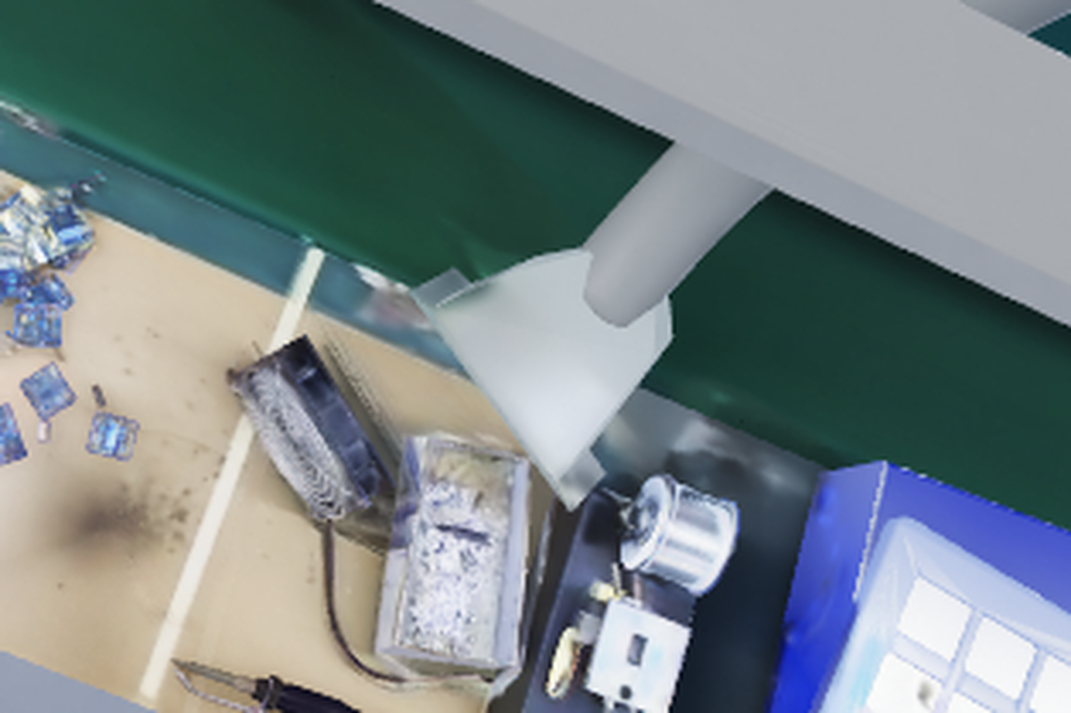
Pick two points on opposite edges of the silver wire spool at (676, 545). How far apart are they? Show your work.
Actual size: about 6.4 cm
Endpoints: (664, 576), (698, 491)
Apparent size = sqrt((698 - 664)^2 + (576 - 491)^2) = 92 px
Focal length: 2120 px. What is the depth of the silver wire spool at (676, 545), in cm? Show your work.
Depth = focal length * actual size / apparent size = 2120 * 6.4 / 92 = 147.5 cm
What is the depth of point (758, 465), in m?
1.67
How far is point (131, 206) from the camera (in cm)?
153.1
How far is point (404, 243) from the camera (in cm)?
160.1
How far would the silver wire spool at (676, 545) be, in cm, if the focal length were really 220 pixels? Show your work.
Depth = focal length * actual size / apparent size = 220 * 6.4 / 92 = 15.3 cm
